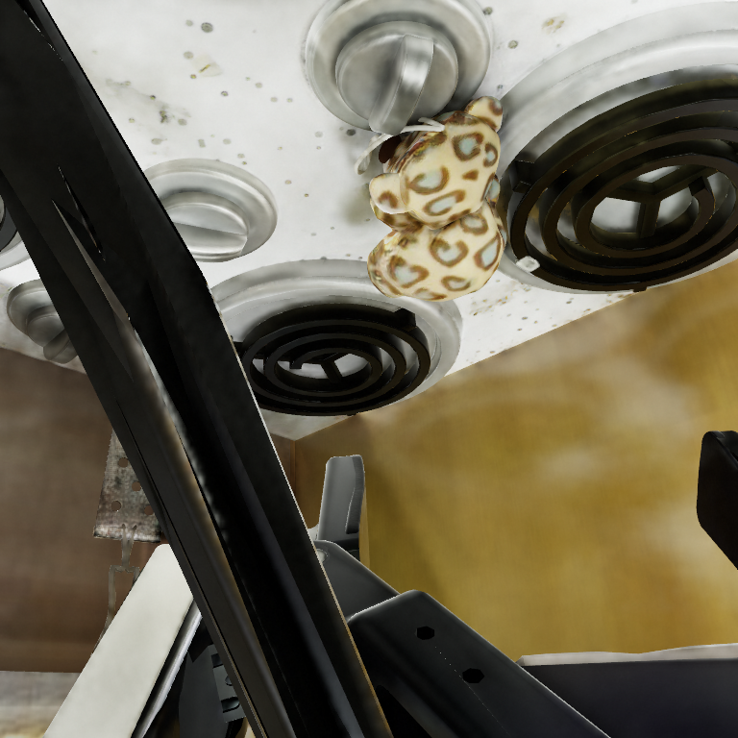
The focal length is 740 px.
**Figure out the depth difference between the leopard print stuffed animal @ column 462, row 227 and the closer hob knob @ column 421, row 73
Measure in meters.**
The leopard print stuffed animal @ column 462, row 227 is 0.033 m farther back.

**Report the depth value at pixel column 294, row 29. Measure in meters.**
It's 0.207 m away.

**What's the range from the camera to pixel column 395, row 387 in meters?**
Its depth is about 0.385 m.

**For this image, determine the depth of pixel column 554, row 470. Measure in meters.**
0.342 m or so.

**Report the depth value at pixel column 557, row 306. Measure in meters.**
That's 0.347 m.

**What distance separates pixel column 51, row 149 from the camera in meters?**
0.022 m or so.

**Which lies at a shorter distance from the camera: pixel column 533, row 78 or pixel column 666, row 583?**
Pixel column 533, row 78, it seems.

